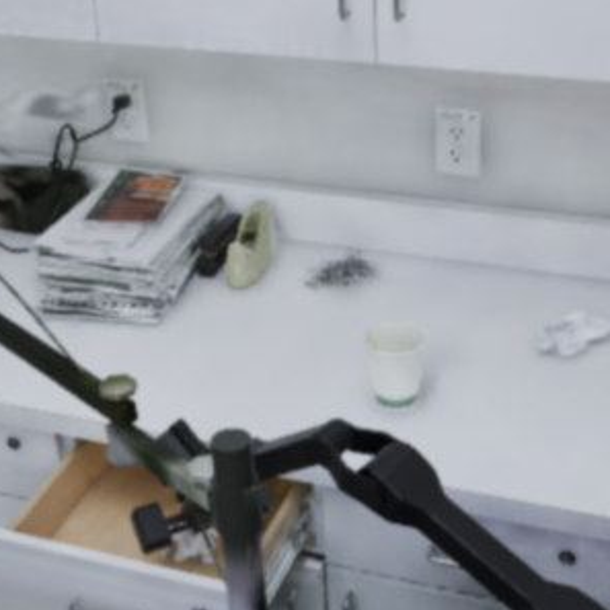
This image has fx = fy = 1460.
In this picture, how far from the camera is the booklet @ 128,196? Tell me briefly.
2.49 meters or so.
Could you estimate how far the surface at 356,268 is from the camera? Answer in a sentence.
The depth is 2.44 meters.
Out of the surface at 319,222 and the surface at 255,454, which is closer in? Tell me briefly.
Looks like the surface at 255,454.
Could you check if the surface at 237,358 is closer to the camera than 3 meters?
Yes
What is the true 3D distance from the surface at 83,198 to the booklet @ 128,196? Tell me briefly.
About 0.16 meters.
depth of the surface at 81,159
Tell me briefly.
Roughly 2.66 meters from the viewpoint.
